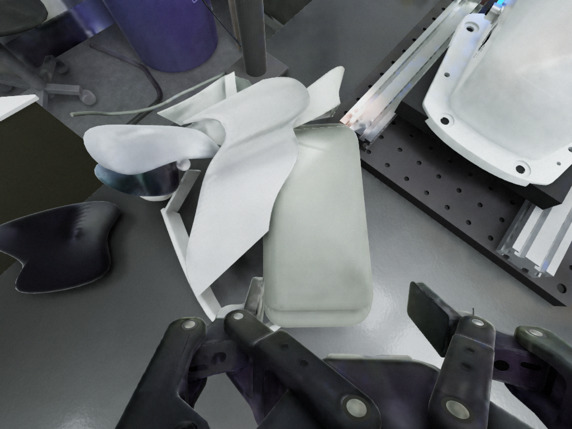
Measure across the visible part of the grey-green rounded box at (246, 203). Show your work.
Real span ≈ 18.5 cm
Edges: (160, 212), (363, 191)
Span in pixels = √((363 − 160)² + (212 − 191)²) = 204 px
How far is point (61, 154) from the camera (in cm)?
50.9
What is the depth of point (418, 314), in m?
0.142
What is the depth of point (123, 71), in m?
1.354
